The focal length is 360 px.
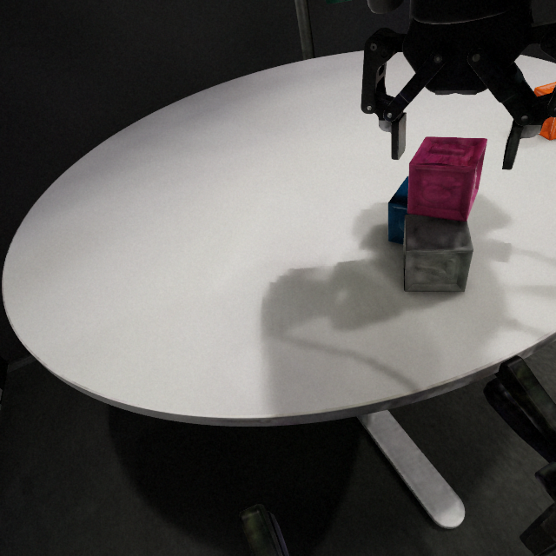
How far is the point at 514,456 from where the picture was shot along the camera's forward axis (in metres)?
0.88

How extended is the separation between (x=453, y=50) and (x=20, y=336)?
0.52 m

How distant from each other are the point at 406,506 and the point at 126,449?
798 mm

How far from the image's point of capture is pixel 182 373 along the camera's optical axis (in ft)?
1.14

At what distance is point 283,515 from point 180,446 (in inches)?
14.28

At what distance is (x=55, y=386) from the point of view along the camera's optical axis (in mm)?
1335

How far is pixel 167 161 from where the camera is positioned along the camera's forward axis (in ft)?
2.34

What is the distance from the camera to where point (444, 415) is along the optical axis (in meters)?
0.98

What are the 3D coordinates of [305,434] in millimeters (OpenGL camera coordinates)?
(77, -440, -1023)

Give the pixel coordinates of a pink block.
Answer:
(444,162)

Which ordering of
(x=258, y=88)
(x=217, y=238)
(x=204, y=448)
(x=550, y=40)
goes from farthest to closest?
(x=204, y=448) > (x=258, y=88) > (x=217, y=238) > (x=550, y=40)

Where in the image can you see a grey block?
(445, 257)

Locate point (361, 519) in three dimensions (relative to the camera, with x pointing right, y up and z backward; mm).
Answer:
(197, -567, -856)

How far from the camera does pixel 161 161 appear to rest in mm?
718

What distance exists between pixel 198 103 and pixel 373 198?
25.48 inches

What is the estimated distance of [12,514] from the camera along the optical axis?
3.386 ft

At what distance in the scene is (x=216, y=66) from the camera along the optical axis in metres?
1.10

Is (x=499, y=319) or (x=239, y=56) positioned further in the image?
(x=239, y=56)

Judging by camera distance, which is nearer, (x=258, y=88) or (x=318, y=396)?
(x=318, y=396)
